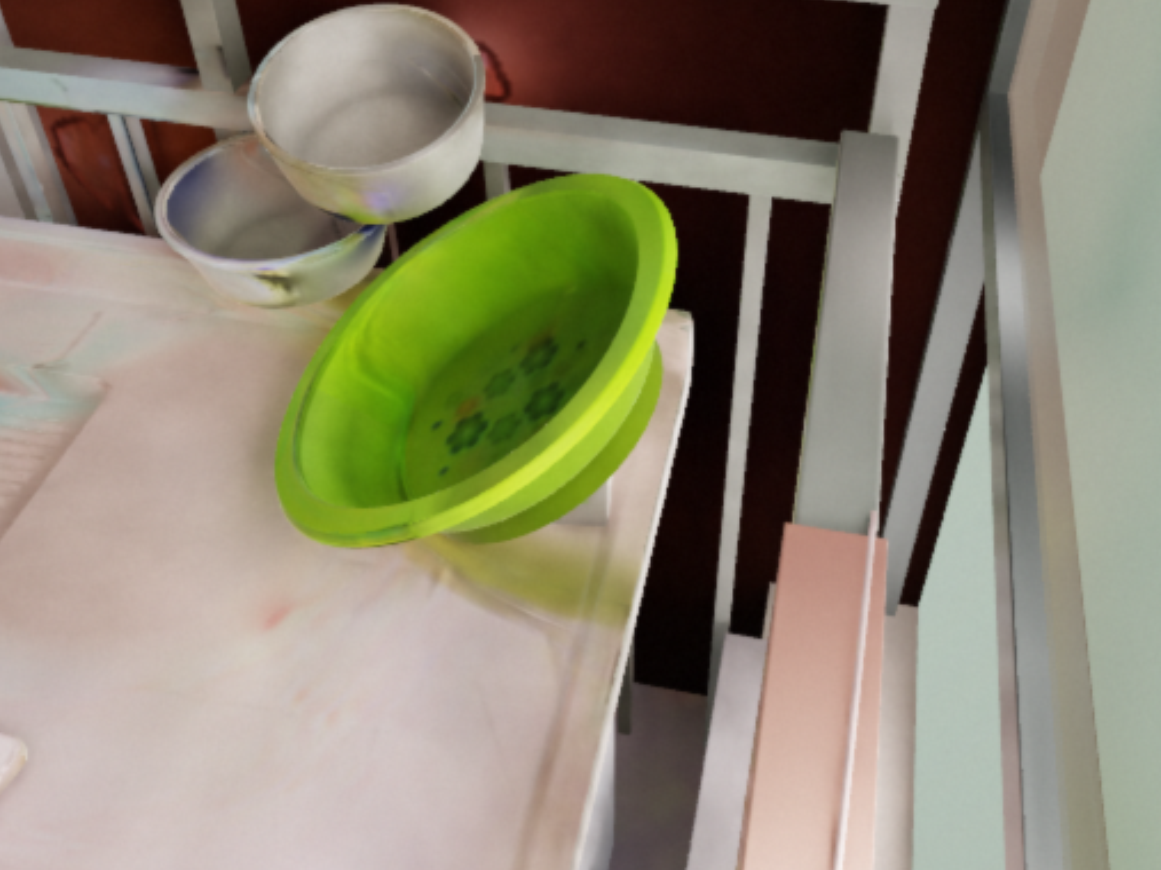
Q: Can I get the width of the white bowl at (x=381, y=88)?
A: I'd say 7.7in.
Q: What's the distance to the green plastic basin at (x=452, y=413) from the camera position?
A: Approximately 39.5in.
